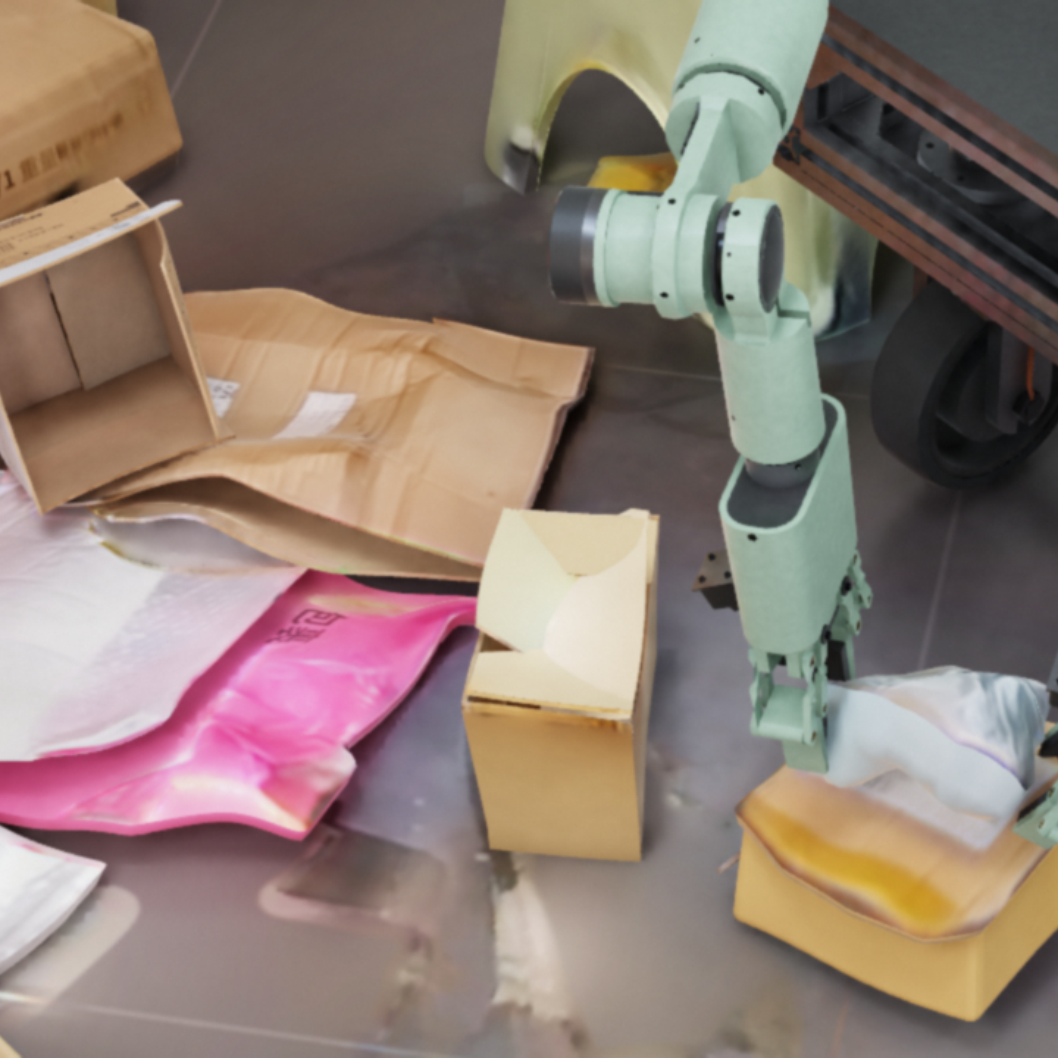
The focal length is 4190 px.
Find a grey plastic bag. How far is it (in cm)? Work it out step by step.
Position in the image: (988, 756)
Opposite edges: (827, 719), (1034, 753)
Size in the image = sqrt((1034 - 827)^2 + (753 - 719)^2) = 210 px
True size ≈ 11.2 cm
Depth = focal length * true size / size in the image = 4190 * 11.2 / 210 = 223.5 cm
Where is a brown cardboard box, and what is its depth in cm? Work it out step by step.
Position in the image: (93, 340)
Opposite edges: (43, 207), (141, 468)
Size in the image = sqrt((141 - 43)^2 + (468 - 207)^2) = 279 px
True size ≈ 17.1 cm
Depth = focal length * true size / size in the image = 4190 * 17.1 / 279 = 256.8 cm
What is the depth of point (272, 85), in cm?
289.7
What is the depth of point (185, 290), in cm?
271.9
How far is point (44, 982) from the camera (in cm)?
225.5
